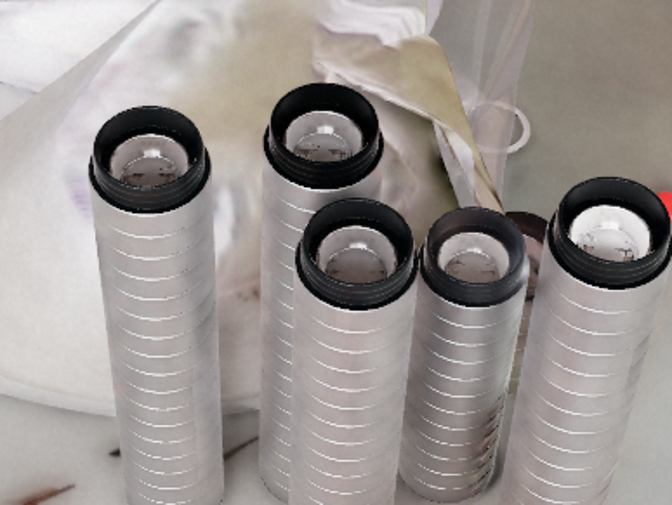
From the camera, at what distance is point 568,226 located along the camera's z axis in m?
1.04

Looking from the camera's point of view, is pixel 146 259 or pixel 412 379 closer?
pixel 146 259

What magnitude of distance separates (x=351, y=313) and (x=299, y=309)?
41mm

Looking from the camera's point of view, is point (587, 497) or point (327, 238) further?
point (587, 497)

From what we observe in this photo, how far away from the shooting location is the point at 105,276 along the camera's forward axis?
1.11m

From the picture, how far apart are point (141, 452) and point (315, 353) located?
217 millimetres

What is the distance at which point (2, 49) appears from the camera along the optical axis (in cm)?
153.4

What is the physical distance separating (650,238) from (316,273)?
17.8 cm

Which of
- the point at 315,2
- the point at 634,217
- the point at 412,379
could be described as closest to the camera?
the point at 634,217

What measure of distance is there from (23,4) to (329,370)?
544mm

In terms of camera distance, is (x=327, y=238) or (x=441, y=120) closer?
(x=327, y=238)

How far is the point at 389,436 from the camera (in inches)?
45.33

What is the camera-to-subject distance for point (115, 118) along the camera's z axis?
1054 millimetres

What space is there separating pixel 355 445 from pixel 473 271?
0.433ft

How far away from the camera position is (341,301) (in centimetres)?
102.8

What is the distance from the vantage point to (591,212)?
104.6 cm

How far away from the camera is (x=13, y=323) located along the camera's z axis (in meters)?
1.34

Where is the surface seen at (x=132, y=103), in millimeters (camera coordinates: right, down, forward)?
(-136, -100, 1291)

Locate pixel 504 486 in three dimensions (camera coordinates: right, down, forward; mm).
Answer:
(106, 148, 1226)

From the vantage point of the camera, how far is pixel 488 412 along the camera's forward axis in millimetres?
1254

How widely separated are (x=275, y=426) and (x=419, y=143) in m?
0.22

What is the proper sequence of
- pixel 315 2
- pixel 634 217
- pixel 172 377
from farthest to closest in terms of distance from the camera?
pixel 315 2
pixel 172 377
pixel 634 217

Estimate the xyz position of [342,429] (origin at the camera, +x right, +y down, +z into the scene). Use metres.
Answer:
(0.004, 0.103, 1.124)
